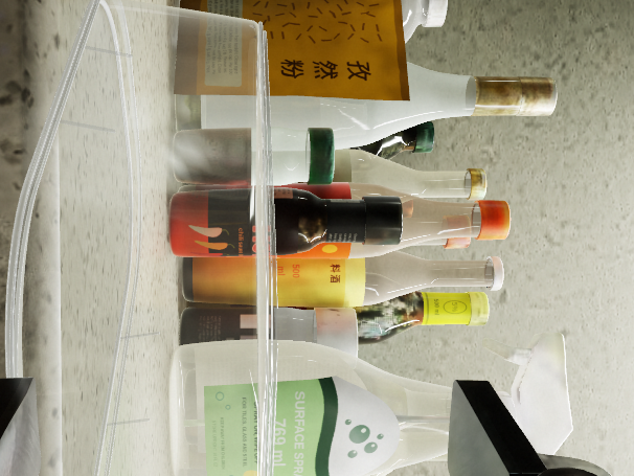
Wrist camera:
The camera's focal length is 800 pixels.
Gripper needs to face the spot at (x=288, y=412). What's the shift across and up/down? -> right 3 centimeters, down 17 centimeters
Depth of the spot at (x=297, y=82) from the viewer? -> 56 centimeters
lateral/vertical alignment correction for the spot at (x=15, y=102) -> left 6 centimeters, up 6 centimeters
For this image, determine the depth of the small dark sauce bottle at (x=295, y=208). -> 53 centimeters
what is distance of the spot at (x=288, y=412) to the camera -> 53 centimeters
Tell me if the tool tip is pointed at the small dark sauce bottle at (x=295, y=208) with no more than 3.5 centimeters of miss. -> no
Tell me the distance from the viewpoint to the spot at (x=15, y=102). -> 21 centimeters
Is the spot at (x=297, y=82) found on the right side of the jaws from the camera's view? -> yes
